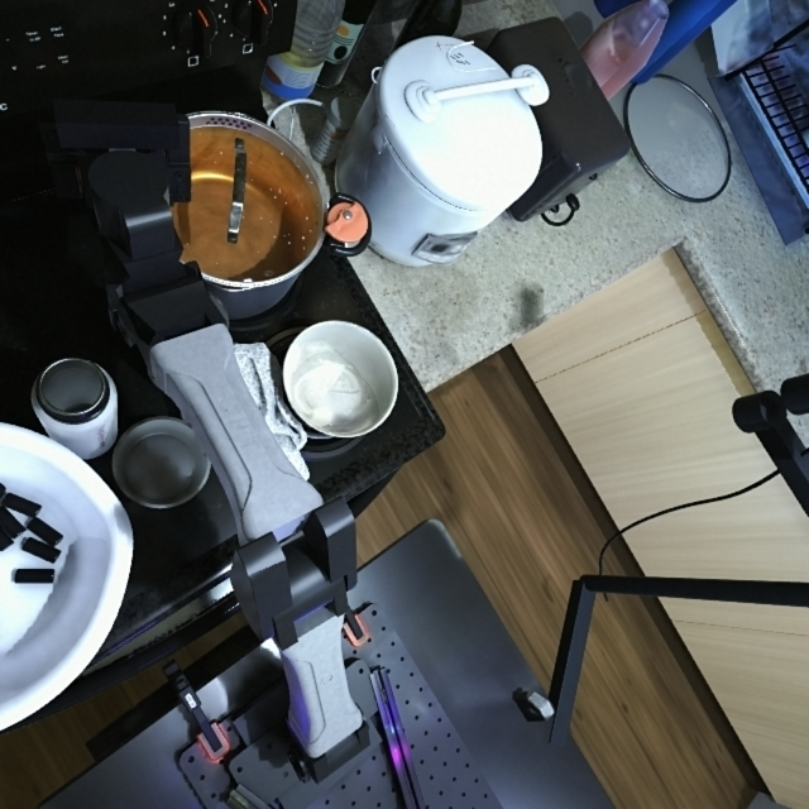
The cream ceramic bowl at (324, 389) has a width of 16 cm.
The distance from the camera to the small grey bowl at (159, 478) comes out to 78 cm.
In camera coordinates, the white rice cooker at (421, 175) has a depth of 83 cm.
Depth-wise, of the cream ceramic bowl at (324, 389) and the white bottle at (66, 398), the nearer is the white bottle.
